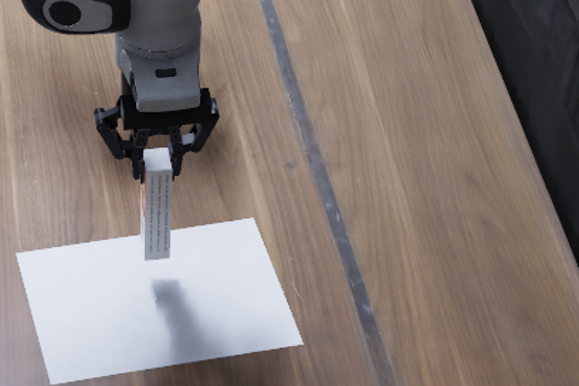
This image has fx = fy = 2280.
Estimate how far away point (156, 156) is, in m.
2.444
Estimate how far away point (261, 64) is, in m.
2.893
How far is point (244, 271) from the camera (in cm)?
257.7
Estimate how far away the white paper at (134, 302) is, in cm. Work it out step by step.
True span ≈ 28.0 cm
Edge pixels: (32, 319), (278, 279)
Span in pixels = √((278 - 32)² + (319 - 279)²) = 249 px
Distance from the camera = focal length × true span / span in pixels = 2280 × 28.0 / 249 = 256.4 cm
